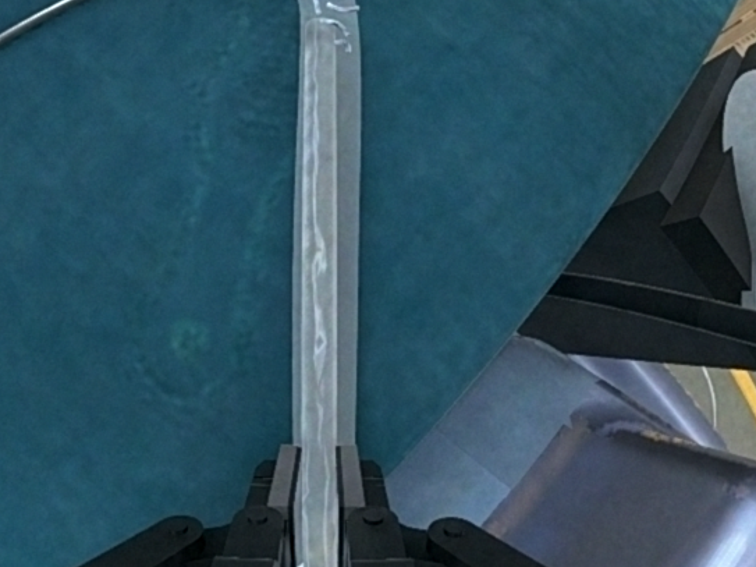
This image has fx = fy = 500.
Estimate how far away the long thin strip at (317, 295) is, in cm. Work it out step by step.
True size ≈ 2.0 cm
Opposite edges: (292, 296), (357, 295)
Size in the image = √((357 - 292)² + (296 - 295)²) = 65 px
Distance from the camera = focal length × true size / size in the image = 500 × 2.0 / 65 = 15.4 cm
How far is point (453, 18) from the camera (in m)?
0.19
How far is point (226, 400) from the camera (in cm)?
17.7
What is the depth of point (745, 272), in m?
0.17
